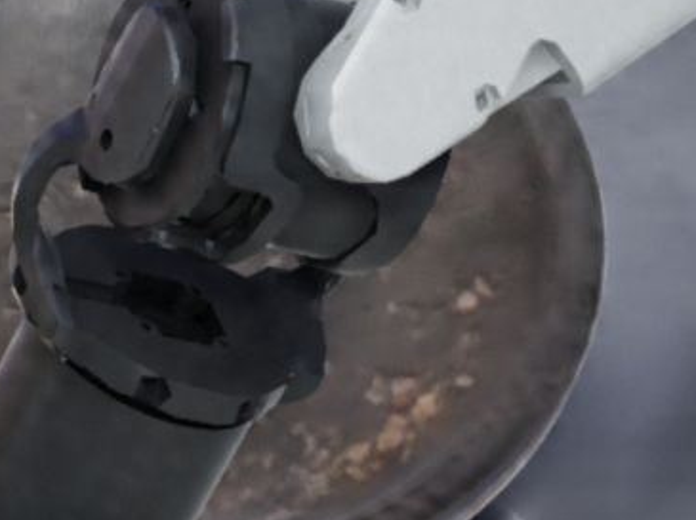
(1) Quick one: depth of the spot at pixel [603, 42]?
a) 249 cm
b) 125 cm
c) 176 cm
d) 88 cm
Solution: d
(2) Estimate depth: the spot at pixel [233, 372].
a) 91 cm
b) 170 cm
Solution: a
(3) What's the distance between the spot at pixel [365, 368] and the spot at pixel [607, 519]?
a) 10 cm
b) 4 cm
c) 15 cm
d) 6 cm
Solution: a
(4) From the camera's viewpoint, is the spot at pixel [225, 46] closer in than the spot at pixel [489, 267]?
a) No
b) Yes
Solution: b
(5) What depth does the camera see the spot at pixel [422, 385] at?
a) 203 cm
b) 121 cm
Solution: b
